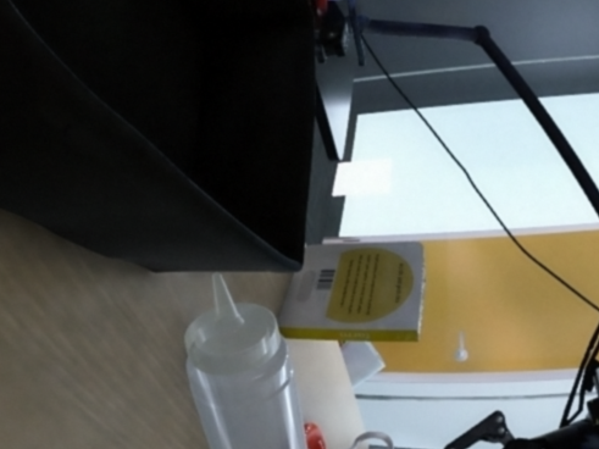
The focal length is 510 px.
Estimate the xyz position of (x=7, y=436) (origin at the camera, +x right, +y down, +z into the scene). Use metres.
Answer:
(-0.088, 0.070, 0.132)

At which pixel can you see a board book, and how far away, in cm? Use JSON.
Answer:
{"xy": [381, 311], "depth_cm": 35.0}

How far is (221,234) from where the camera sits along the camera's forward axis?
14.3 cm

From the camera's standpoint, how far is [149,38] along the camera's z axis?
0.20 m

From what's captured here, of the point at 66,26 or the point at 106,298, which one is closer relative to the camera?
the point at 66,26

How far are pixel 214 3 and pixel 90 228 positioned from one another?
0.14 m

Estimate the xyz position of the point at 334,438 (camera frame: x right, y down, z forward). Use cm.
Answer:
(4.7, 23.9, 54.0)

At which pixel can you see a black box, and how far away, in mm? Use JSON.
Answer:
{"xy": [18, 29], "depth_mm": 65}

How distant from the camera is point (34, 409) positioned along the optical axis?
5.68 inches

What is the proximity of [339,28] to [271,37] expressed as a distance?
9.80 inches

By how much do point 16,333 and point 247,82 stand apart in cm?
16.0

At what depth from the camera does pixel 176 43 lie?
22.7 cm

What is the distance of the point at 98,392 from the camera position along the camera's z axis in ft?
0.58

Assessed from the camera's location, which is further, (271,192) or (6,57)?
(271,192)

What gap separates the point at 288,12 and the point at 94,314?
6.60 inches

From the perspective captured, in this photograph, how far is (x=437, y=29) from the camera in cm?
72.3

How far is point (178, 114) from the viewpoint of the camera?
0.23 meters

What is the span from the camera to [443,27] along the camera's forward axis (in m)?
0.73

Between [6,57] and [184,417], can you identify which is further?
[184,417]

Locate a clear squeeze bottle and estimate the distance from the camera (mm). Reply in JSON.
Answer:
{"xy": [261, 438], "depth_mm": 224}
